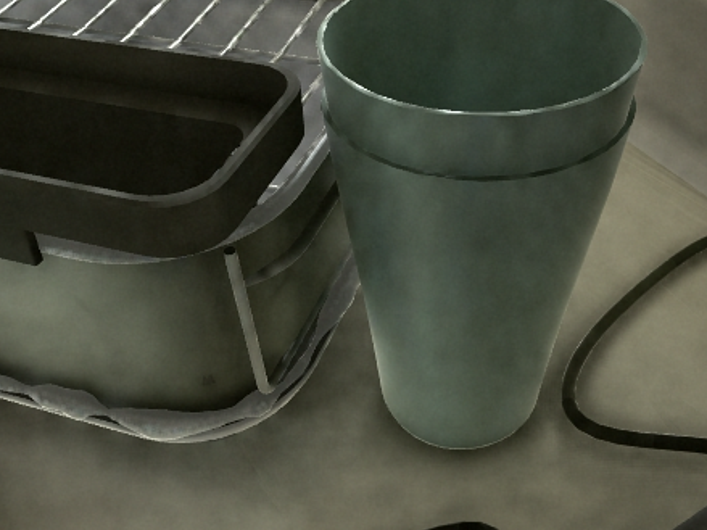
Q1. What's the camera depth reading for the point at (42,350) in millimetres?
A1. Roughly 268 mm.

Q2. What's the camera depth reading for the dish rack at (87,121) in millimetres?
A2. Roughly 268 mm.

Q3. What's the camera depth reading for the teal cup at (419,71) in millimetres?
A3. Roughly 279 mm.

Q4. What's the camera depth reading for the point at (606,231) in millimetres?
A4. Roughly 396 mm.

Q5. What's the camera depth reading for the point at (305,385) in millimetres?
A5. Roughly 331 mm.

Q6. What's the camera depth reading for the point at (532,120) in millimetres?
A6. Roughly 199 mm.

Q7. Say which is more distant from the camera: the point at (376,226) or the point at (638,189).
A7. Probably the point at (638,189).

